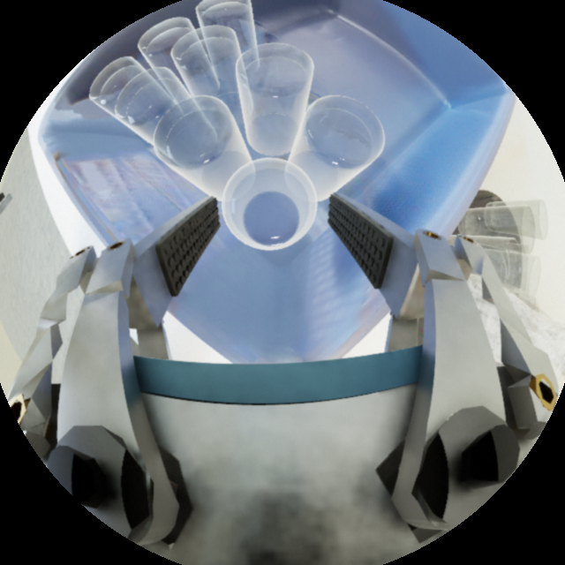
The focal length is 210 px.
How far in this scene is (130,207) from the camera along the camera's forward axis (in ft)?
0.370

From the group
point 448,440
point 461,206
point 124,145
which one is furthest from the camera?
point 124,145

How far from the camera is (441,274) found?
0.029 metres

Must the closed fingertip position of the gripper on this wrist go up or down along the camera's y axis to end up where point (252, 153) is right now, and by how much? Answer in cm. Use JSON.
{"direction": "up", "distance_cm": 10.1}

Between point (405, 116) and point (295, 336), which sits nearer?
point (295, 336)

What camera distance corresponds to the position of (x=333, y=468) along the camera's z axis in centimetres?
1.2

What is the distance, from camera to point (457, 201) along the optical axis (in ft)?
0.318

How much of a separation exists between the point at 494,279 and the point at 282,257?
0.212 meters

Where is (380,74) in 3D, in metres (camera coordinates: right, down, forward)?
(0.149, -0.317, 0.173)

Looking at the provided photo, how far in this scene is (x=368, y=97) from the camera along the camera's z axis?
18.6cm

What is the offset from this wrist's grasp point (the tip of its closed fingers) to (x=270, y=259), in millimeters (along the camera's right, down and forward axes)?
(-8, 23, 106)

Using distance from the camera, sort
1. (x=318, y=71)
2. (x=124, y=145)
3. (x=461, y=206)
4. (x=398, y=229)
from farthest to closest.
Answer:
1. (x=318, y=71)
2. (x=124, y=145)
3. (x=461, y=206)
4. (x=398, y=229)

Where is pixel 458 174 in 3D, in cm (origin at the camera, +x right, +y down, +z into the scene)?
(13.8, -8.5, 10.4)

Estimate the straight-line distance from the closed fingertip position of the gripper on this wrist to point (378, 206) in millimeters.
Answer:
107

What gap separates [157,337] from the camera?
52 millimetres

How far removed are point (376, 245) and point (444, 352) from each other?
0.183ft

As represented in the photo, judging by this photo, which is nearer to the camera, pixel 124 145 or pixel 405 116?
pixel 124 145

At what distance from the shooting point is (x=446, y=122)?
160 millimetres

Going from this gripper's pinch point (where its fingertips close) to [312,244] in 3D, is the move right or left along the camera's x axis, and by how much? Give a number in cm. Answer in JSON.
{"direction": "right", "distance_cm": 3.9}

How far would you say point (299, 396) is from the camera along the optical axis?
1.9 cm

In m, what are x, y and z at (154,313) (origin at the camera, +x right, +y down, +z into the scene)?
(-0.038, 0.009, 0.054)

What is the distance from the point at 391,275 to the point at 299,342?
3.42 inches

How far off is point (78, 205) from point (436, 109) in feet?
1.538

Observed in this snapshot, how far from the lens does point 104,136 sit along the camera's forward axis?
5.16 inches

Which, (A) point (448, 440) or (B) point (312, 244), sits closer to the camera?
(A) point (448, 440)

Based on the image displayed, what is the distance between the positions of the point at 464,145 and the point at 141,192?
0.299 meters
